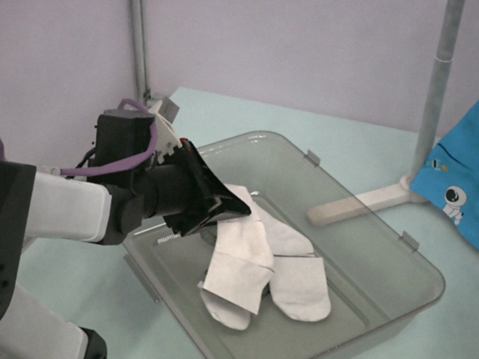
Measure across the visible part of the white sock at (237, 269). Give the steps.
True size ≈ 15.1 cm
Edges: (223, 324), (255, 206)
Size in the image = √((255 − 223)² + (324 − 206)²) = 122 px
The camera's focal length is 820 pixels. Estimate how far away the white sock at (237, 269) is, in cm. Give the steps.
Depth = focal length × true size ÷ size in the image = 820 × 15.1 ÷ 122 = 101.5 cm
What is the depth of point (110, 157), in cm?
85.5
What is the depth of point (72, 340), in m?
0.769
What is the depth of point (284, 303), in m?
1.050
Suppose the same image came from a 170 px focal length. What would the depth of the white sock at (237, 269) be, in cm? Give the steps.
Depth = focal length × true size ÷ size in the image = 170 × 15.1 ÷ 122 = 21.0 cm
